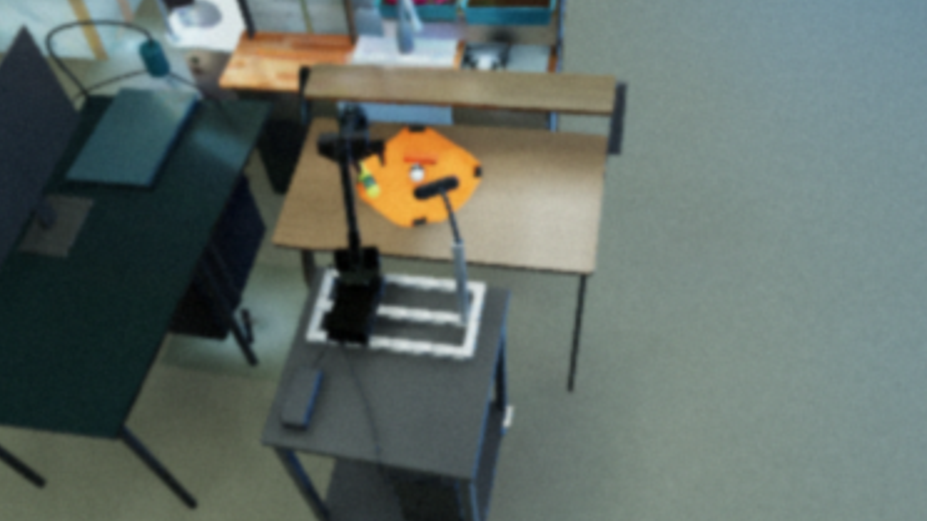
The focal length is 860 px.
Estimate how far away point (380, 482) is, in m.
2.399
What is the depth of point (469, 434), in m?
1.806
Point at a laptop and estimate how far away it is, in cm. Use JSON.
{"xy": [143, 145], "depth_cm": 246.3}
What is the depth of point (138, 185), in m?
2.399
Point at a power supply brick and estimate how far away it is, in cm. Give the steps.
Location: (292, 415)
Opposite edges: (292, 428), (310, 366)
Span in the image = √((310 − 292)² + (428 − 366)²) = 65 px
Actual span ≈ 14.4 cm
Distance = focal length × actual span / span in the image = 860 × 14.4 / 65 = 190.5 cm
